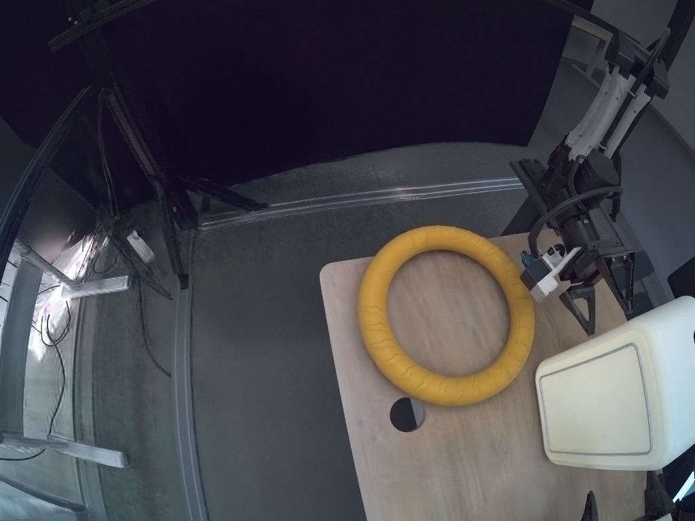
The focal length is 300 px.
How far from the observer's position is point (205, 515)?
2.125 feet

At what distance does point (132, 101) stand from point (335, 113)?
0.827 m

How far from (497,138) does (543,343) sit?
59.85 inches

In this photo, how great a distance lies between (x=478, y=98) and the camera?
1296mm

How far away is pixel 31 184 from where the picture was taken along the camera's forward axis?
14.40 inches

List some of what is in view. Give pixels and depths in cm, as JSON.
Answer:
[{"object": "yellow ring", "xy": [483, 387], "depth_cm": 34.3}, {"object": "white plastic bin", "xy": [612, 384], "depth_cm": 21.4}]

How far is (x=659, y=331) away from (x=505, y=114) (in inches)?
63.61

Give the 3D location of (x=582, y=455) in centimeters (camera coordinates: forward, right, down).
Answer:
(23.4, 29.1, 24.2)

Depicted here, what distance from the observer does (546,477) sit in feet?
0.986

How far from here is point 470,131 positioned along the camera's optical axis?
147.9 centimetres

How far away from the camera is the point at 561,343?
40.9cm

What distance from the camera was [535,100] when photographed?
1.291 m

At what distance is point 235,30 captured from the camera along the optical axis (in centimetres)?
76.5

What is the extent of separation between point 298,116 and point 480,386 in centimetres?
118.2

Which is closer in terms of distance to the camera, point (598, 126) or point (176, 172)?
point (598, 126)

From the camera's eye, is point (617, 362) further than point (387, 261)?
No

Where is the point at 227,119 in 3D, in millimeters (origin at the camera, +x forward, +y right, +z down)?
(1031, -472, -558)

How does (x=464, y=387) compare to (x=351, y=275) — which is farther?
(x=351, y=275)
